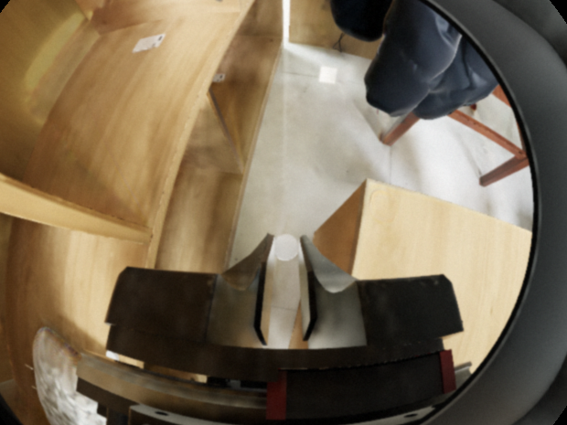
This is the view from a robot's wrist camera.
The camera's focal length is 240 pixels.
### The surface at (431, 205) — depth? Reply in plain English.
The depth is 0.208 m.

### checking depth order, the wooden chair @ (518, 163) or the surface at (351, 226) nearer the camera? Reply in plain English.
Pretty sure it's the surface at (351, 226).

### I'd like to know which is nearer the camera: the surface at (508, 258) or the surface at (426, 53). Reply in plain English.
the surface at (508, 258)

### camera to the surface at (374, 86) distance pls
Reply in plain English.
About 0.362 m from the camera.

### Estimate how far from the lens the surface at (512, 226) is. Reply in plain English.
0.203 m, roughly.

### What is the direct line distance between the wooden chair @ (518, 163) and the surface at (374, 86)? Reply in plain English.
Best guess: 0.578 m.

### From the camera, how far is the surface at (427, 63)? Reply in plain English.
I'd estimate 0.253 m.

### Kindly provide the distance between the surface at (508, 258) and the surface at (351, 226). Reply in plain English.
Straight line: 0.214 m.

